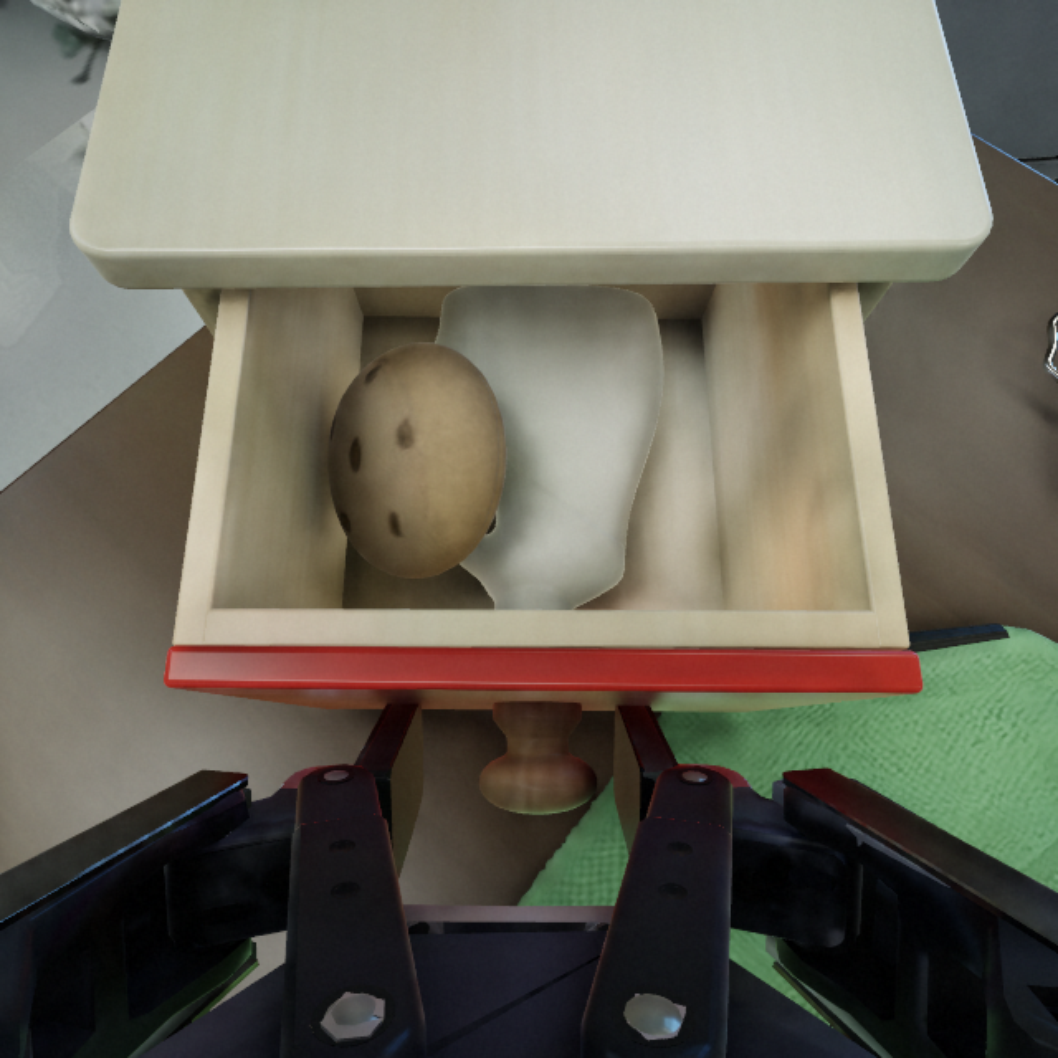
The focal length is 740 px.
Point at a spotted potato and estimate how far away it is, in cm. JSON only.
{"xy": [414, 480], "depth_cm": 15.4}
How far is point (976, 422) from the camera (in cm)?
23.3
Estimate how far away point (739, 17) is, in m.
0.134
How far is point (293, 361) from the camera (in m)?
0.154
